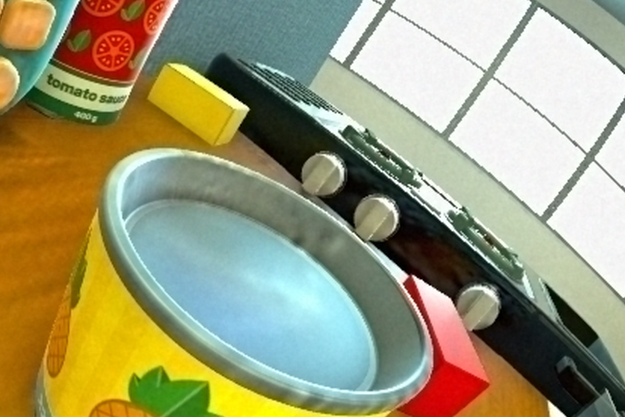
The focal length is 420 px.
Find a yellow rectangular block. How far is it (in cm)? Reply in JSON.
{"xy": [180, 83], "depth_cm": 26.3}
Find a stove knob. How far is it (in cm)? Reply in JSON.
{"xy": [479, 310], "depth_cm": 24.5}
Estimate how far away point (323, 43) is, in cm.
50.8
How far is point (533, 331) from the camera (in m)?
0.24
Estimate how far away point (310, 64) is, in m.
0.52
